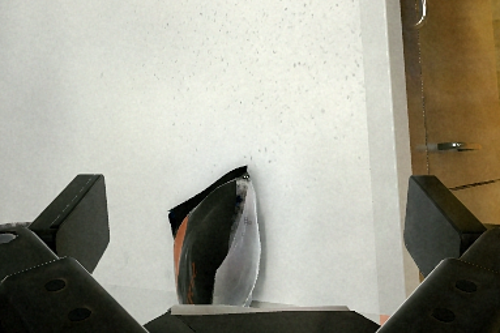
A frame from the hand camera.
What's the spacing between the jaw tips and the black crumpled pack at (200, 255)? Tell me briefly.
Something like 244 mm.
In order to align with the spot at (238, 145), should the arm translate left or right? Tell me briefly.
Left.
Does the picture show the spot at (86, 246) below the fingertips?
Yes.
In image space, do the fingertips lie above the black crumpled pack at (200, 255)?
Yes.
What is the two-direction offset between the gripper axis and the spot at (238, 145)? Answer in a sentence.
Shift 12 mm to the left and 72 mm down.
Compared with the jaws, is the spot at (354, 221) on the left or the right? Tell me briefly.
Hmm, right.
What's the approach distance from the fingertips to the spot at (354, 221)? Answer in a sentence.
It's 207 mm.
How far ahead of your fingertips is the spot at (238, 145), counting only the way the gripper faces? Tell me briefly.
284 mm along the approach axis.
